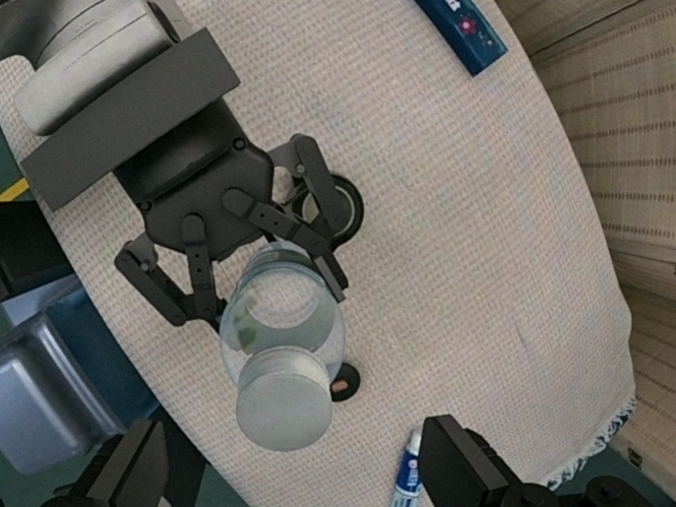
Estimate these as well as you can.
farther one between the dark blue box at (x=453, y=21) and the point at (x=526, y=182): point at (x=526, y=182)
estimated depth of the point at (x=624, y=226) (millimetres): 646
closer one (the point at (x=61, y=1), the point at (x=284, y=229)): point at (x=61, y=1)
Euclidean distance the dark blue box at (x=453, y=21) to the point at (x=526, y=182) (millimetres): 249
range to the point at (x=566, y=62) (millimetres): 651
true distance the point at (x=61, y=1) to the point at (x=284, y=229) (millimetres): 166
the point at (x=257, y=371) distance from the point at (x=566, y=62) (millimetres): 840
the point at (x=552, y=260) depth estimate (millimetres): 561
